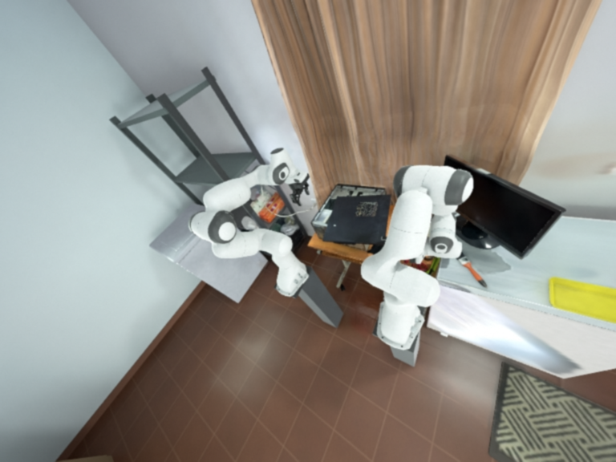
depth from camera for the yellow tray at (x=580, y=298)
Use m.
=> Around 0.778 m
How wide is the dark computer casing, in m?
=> Around 0.361 m
